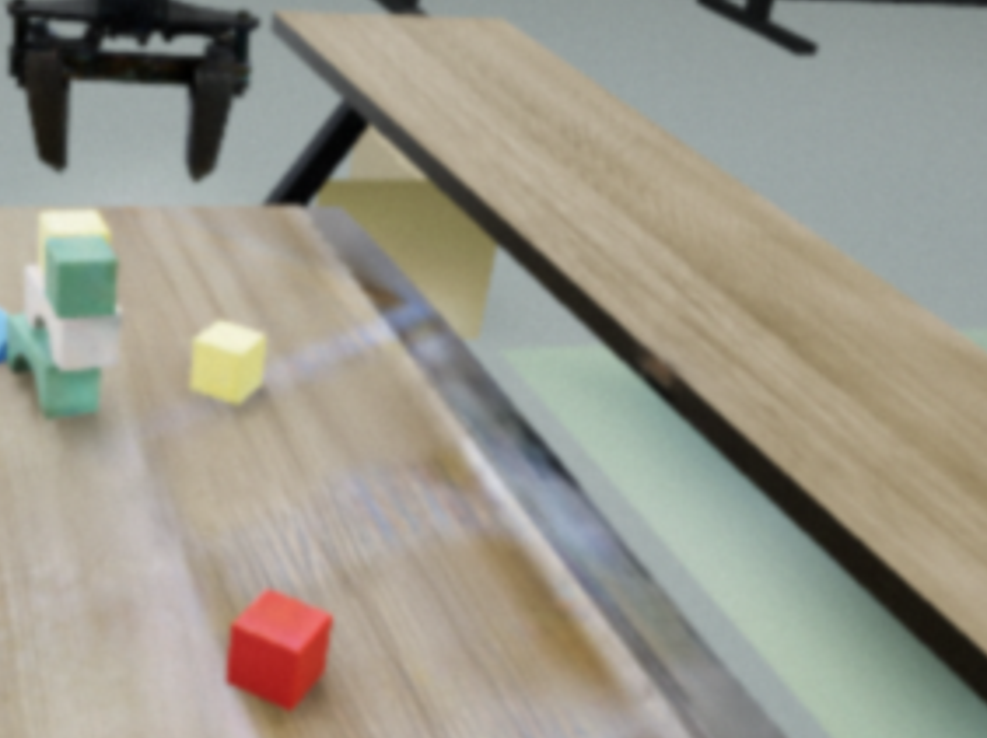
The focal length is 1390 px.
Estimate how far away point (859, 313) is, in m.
0.59
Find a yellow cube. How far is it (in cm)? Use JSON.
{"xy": [229, 375], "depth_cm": 73.1}
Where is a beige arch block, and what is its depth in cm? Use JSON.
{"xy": [103, 351], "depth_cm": 69.1}
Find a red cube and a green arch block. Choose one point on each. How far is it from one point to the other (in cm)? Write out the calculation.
Red cube: pixel (292, 659), depth ≈ 52.6 cm
Green arch block: pixel (64, 389), depth ≈ 70.0 cm
Offset in the image plane ≈ 16.2 cm
Depth offset = 70.0 − 52.6 = 17.4 cm
Total distance = √(offset in the image plane² + depth offset²) = √(16.2² + 17.4²) = 23.8 cm
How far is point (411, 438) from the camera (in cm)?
72.8
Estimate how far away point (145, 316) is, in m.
0.82
